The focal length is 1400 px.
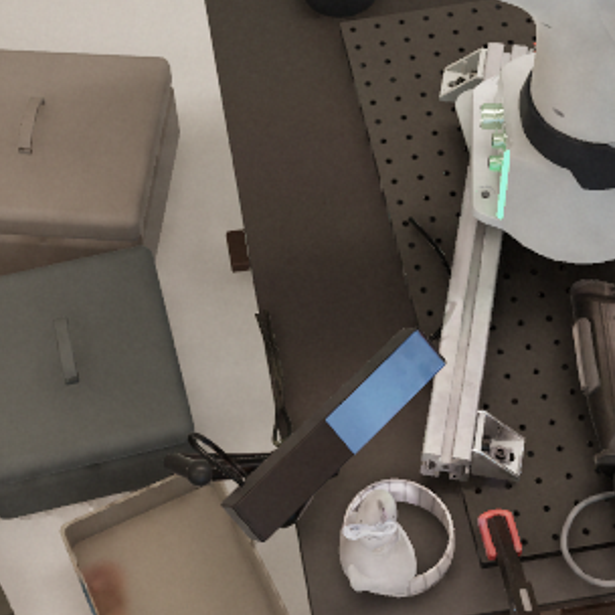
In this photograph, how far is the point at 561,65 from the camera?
1050mm

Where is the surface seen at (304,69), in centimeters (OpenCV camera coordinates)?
(-0.3, -24.3, 143.2)

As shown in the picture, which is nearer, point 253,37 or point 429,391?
point 429,391

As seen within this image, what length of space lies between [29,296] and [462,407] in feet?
3.295

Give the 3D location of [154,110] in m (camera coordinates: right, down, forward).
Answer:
(-0.236, -0.304, 2.147)

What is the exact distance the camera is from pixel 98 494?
6.429 feet

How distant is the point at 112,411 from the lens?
1.891 m

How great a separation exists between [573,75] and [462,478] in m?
0.338

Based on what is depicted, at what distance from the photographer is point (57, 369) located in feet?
6.335

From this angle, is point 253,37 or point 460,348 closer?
point 460,348

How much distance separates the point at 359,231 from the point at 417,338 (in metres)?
0.416

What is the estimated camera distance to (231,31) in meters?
1.465

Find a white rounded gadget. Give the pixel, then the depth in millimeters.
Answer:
(397,571), 1088 millimeters

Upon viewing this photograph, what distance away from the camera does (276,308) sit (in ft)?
4.175

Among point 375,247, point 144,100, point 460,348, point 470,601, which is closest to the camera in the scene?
point 470,601

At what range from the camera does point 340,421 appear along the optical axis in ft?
2.918

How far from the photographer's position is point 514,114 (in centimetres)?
118.6

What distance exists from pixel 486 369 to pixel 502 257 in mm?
120
